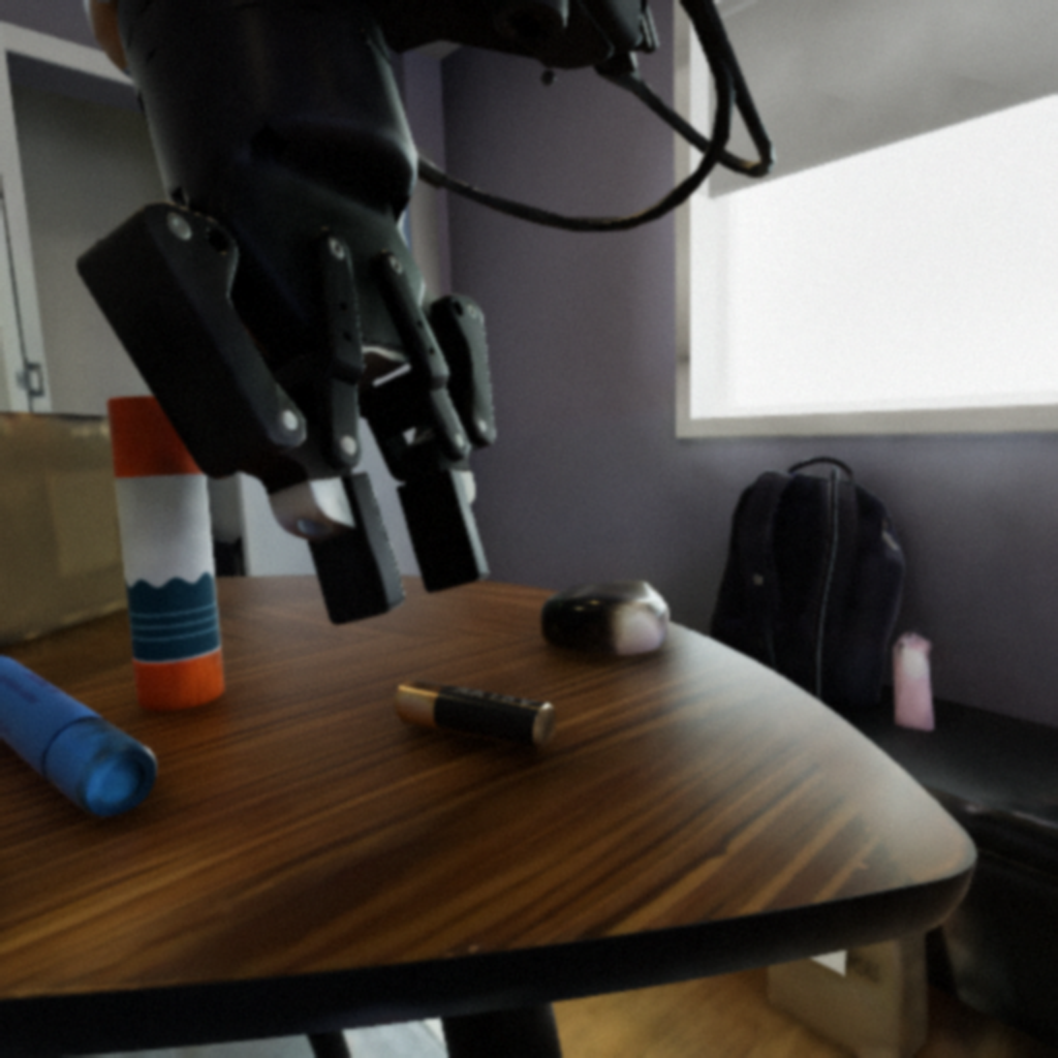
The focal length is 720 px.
[request] Could a parallel gripper set to 3 cm close around the small battery?
[A] Yes [B] No
[reply] A
[request] From the camera, how far is the blue marker seen at (52,709)?
[A] 33.0 cm [B] 19.5 cm [C] 11.5 cm [D] 6.8 cm
[reply] B
[request] Give me the longest visible dimension of the small battery.
[A] 4.9 cm [B] 2.0 cm [C] 7.8 cm [D] 3.1 cm
[reply] A
[request] Give me the range from the camera to the glue stick seen at (151,567).
[A] 23.2 cm [B] 12.3 cm [C] 6.5 cm
[reply] A
[request] Estimate the physical length of the glue stick seen at (151,567) from the picture.
[A] 7.8 cm [B] 11.9 cm
[reply] A
